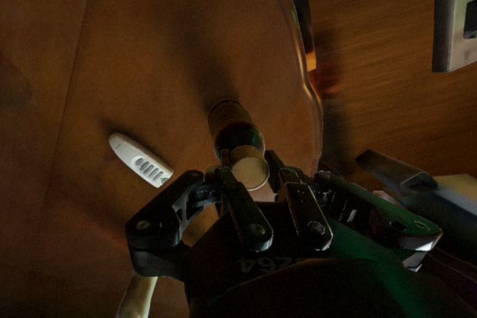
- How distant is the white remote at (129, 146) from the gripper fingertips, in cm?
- 24.6 centimeters.
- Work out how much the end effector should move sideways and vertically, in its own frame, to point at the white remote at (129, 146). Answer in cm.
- 17.7 centimeters left, 4.9 centimeters down.
